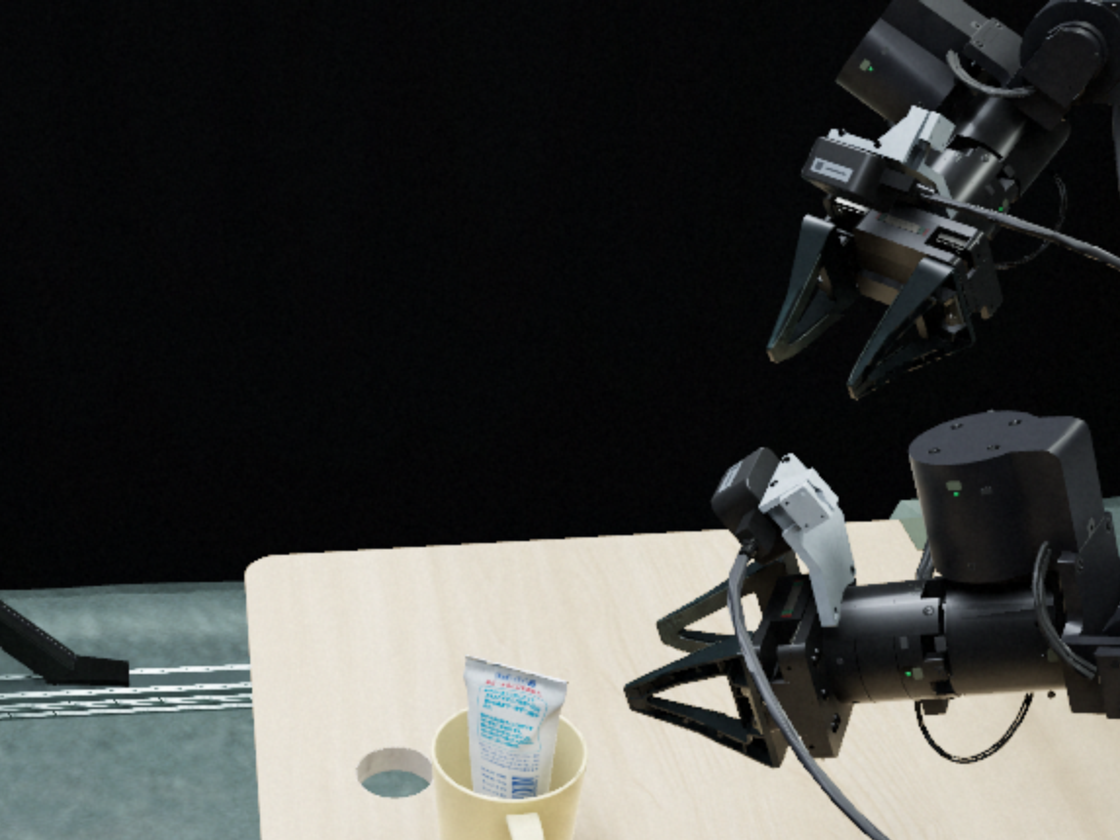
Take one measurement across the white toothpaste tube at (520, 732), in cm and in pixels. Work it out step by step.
True size ≈ 4.9 cm
Edges: (469, 724), (556, 739)
Apparent size = √((556 − 469)² + (739 − 724)²) = 88 px
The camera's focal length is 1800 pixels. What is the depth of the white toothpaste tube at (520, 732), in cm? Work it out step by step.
Distance from the camera = focal length × true size / apparent size = 1800 × 4.9 / 88 = 100.2 cm
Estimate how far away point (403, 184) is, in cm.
212.3
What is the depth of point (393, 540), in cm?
242.8
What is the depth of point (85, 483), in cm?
236.5
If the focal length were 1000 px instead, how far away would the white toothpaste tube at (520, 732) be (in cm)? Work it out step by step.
Distance from the camera = focal length × true size / apparent size = 1000 × 4.9 / 88 = 55.7 cm
